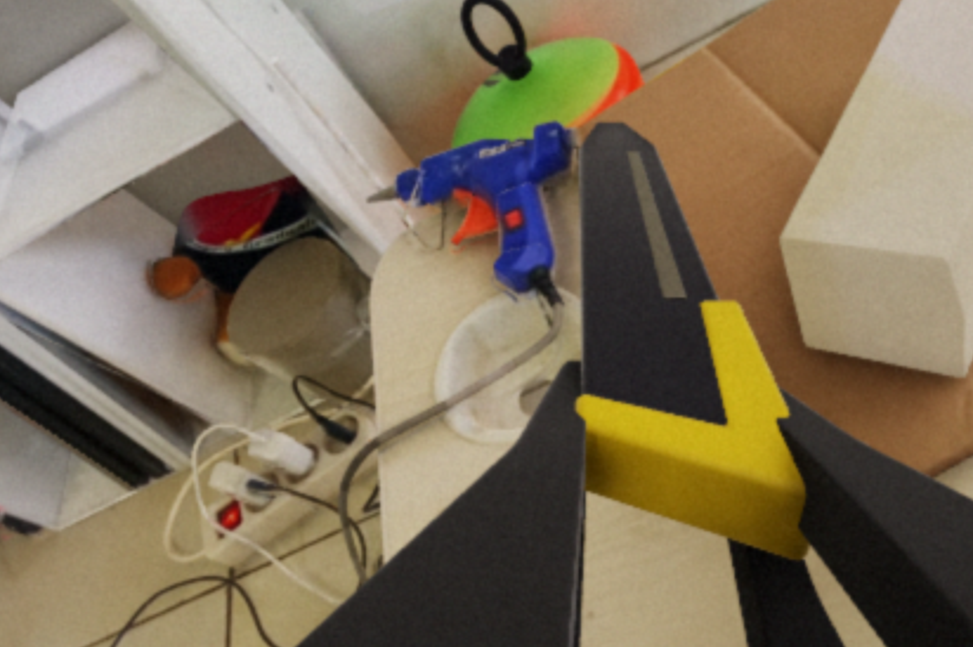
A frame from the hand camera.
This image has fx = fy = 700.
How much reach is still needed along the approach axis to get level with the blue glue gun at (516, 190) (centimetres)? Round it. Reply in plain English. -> 24 cm more.
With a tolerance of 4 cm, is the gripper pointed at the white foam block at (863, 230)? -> Nope
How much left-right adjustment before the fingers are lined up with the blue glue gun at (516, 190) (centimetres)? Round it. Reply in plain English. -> It's 4 cm to the left.
